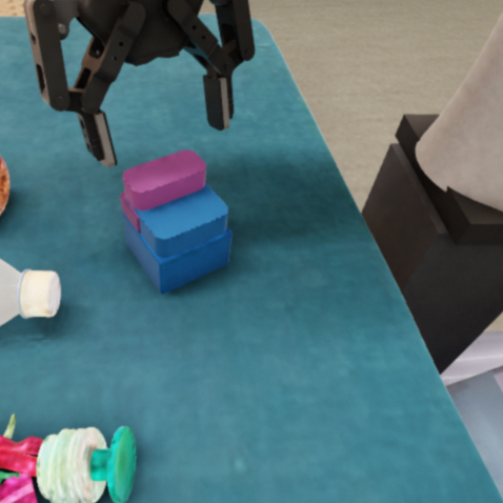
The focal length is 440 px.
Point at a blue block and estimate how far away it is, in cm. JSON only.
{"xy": [170, 252], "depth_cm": 32.5}
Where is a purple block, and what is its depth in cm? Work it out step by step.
Pixel: (159, 175)
Opposite edges: (122, 209), (197, 155)
Size in pixels = sqrt((197 - 122)^2 + (209 - 155)^2) = 92 px
Real size ≈ 7.3 cm
Distance = focal length * real size / size in pixels = 440 * 7.3 / 92 = 34.9 cm
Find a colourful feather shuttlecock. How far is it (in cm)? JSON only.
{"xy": [86, 473], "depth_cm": 24.2}
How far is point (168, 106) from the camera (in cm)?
53.1
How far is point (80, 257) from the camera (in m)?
0.377
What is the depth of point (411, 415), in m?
0.298
